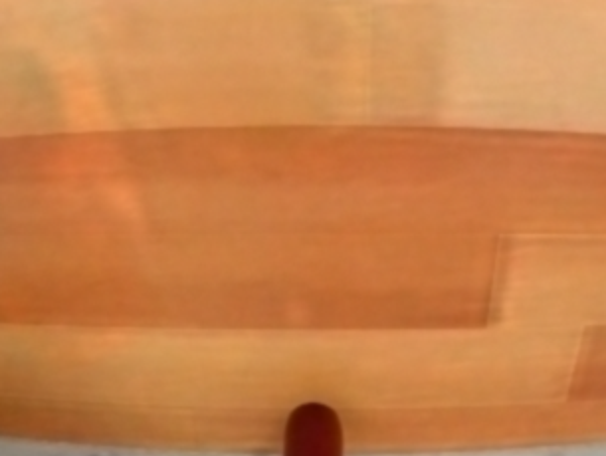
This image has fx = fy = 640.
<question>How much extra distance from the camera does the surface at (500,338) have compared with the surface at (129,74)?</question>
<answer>The offset in depth of the surface at (500,338) relative to the surface at (129,74) is 2.8 cm.</answer>
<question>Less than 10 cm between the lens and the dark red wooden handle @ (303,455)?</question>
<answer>No.</answer>
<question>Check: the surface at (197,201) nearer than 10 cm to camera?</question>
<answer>No.</answer>
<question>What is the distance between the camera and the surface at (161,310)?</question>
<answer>The surface at (161,310) lies at roughly 18.0 cm from the camera.</answer>
